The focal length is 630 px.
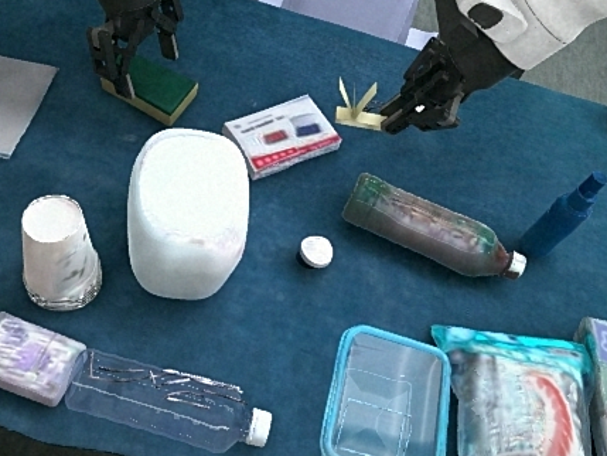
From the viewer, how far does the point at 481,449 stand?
61.1 centimetres

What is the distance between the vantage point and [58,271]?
58.5 cm

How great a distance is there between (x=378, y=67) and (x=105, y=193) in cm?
46.1

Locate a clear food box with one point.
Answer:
[401,442]

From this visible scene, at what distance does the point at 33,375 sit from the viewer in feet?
1.885

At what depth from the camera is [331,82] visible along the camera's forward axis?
0.915 m

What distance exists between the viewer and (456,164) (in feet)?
2.872

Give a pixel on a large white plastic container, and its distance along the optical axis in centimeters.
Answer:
[164, 245], 57.7 centimeters

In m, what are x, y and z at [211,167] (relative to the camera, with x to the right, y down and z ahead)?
(-0.092, -0.060, 0.628)

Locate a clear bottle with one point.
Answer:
[125, 384]

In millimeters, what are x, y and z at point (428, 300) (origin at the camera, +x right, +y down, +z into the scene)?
(146, 85, 744)

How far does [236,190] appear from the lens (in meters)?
0.620

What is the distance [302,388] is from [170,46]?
1.510 ft

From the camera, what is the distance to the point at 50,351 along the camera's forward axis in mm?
589

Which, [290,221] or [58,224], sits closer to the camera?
[58,224]

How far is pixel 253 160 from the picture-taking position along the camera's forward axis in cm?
77.7

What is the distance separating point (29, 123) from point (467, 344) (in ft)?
1.891

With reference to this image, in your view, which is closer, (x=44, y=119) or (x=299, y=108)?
(x=44, y=119)

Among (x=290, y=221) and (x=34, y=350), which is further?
(x=290, y=221)

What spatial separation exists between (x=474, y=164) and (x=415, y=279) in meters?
0.223
